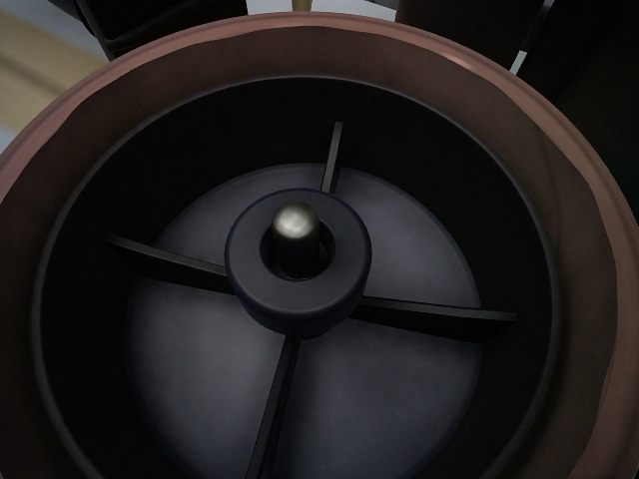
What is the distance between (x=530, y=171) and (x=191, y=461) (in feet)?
0.233

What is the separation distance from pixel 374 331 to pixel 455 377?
0.016 metres

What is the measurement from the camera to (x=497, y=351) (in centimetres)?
6.6

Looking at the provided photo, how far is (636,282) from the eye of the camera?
0.046 m

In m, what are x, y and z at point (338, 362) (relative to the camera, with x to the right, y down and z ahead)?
(0.004, 0.022, 0.073)

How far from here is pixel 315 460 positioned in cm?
6.6

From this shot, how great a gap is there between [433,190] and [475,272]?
0.060ft

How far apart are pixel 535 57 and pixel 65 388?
0.122 m

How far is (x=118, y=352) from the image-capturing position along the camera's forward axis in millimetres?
70

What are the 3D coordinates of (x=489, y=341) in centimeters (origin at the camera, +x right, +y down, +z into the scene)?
(3.0, 1.8, 7.0)

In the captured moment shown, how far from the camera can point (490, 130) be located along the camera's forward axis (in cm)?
6.6

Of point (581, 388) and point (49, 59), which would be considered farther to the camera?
point (49, 59)

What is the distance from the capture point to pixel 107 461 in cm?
4.6

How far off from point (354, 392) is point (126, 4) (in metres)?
0.105

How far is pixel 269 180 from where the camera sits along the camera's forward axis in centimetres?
9.2

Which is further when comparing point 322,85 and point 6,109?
point 6,109

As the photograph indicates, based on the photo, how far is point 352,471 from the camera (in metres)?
0.065

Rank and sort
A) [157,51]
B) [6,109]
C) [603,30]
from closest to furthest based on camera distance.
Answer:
[157,51], [603,30], [6,109]

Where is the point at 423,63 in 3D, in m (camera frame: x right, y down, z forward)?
(0.017, -0.030, 0.067)

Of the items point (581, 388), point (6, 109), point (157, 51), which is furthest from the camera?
point (6, 109)

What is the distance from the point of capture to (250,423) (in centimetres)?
6.8

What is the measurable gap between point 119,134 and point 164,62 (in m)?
0.014
